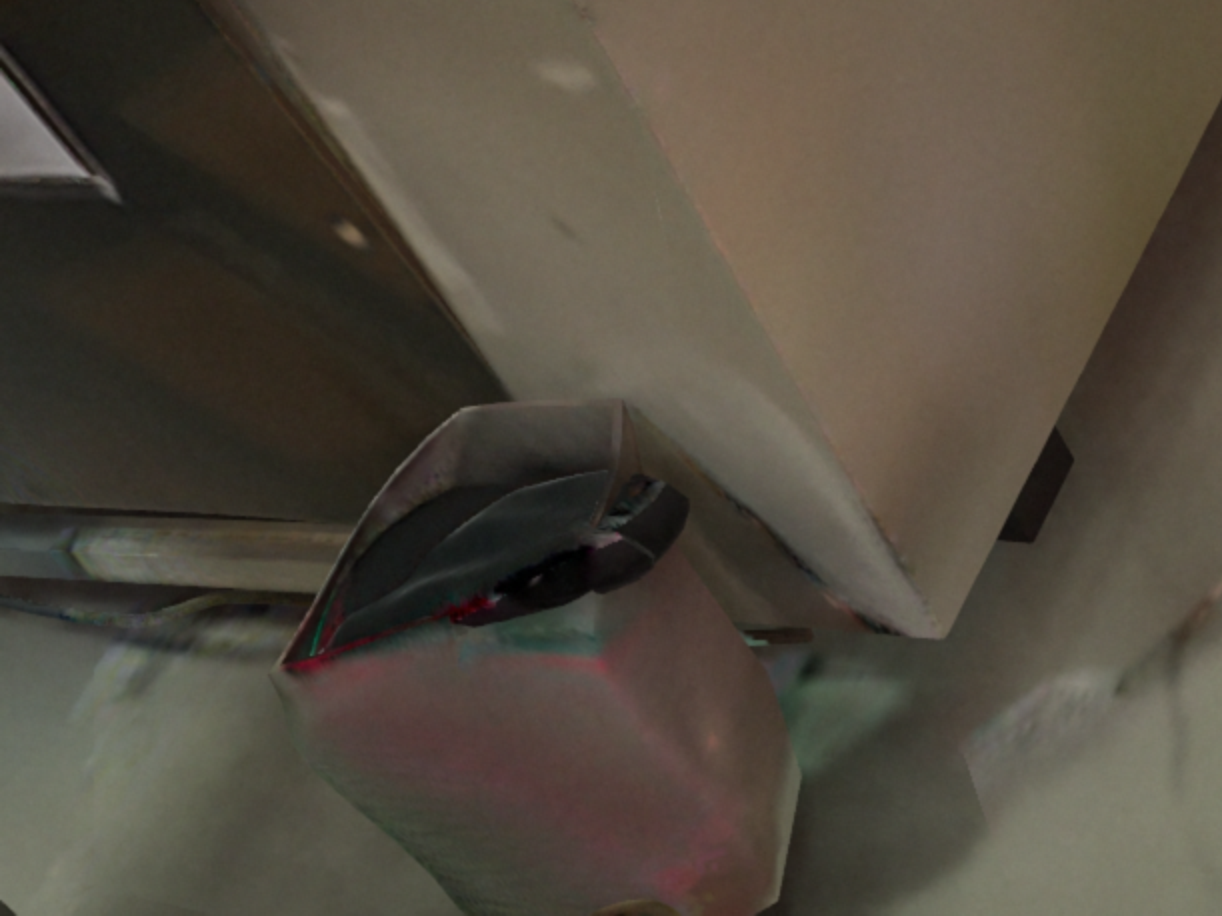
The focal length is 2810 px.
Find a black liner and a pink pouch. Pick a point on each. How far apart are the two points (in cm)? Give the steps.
Black liner: pixel (537, 551), depth: about 121.6 cm
Pink pouch: pixel (595, 733), depth: about 126.2 cm
Difference in the image plane: about 8.6 cm
Depth difference = 126.2 - 121.6 = 4.6 cm
Total distance = sqrt(difference in the image plane^2 + depth difference^2) = sqrt(8.6^2 + 4.6^2) = 9.8 cm
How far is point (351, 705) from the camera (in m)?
1.25
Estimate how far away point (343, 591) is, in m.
1.27
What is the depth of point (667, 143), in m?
1.13
